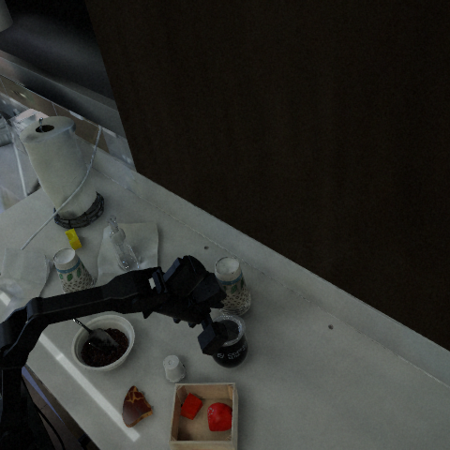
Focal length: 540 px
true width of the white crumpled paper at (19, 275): 0.13 m
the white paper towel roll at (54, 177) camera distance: 1.56 m
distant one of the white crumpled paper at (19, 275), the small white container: the white crumpled paper
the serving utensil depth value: 1.32 m
